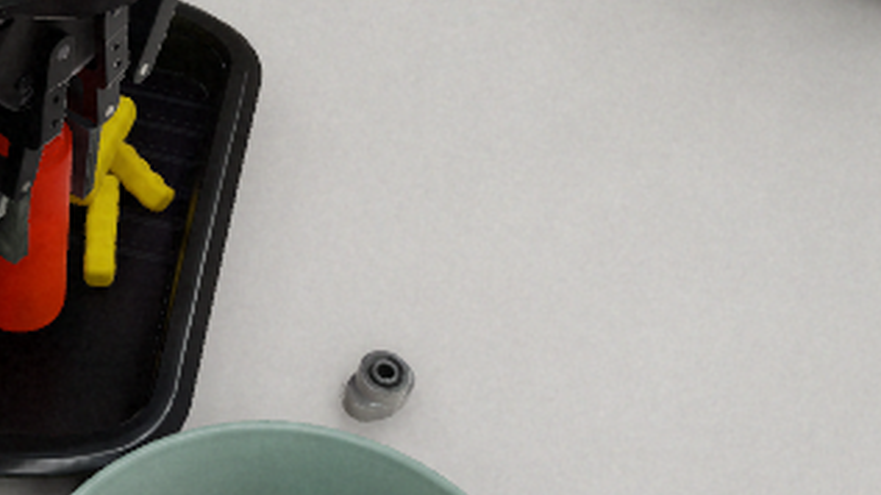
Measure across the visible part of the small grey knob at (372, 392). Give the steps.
Actual size ~ 2.9 cm
Edges: (350, 415), (403, 361)
Size in the image = sqrt((403 - 350)**2 + (415 - 361)**2) = 76 px
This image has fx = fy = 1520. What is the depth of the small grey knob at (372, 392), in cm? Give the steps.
Distance = focal length * actual size / size in the image = 1520 * 2.9 / 76 = 58.0 cm
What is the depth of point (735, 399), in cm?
61.9
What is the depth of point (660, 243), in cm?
66.9
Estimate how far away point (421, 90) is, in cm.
71.1
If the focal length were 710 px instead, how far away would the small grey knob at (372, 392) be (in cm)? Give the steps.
Distance = focal length * actual size / size in the image = 710 * 2.9 / 76 = 27.1 cm
